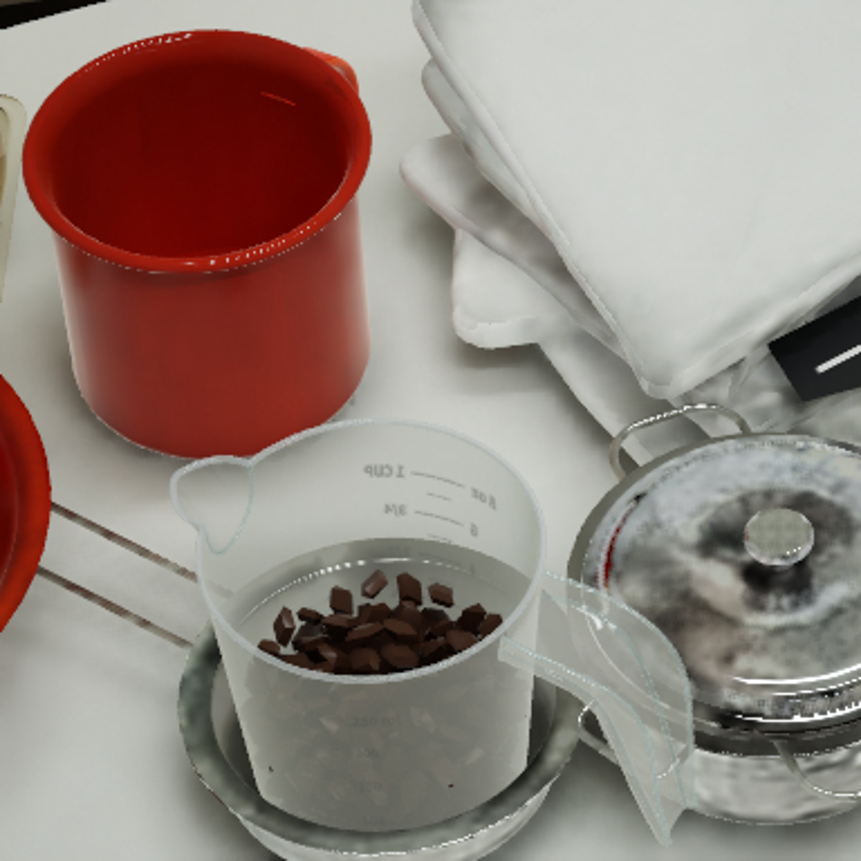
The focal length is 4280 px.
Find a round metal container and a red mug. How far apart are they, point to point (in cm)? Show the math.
Round metal container: at (588, 532), depth: about 106.2 cm
Red mug: at (252, 167), depth: about 116.6 cm
Gap in the image plane: about 13.3 cm
Depth gap = 116.6 - 106.2 = 10.4 cm
Total distance = sqrt(gap in the image plane^2 + depth gap^2) = sqrt(13.3^2 + 10.4^2) = 16.9 cm
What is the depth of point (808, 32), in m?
1.139
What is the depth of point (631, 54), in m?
1.146
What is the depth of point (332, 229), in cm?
110.3
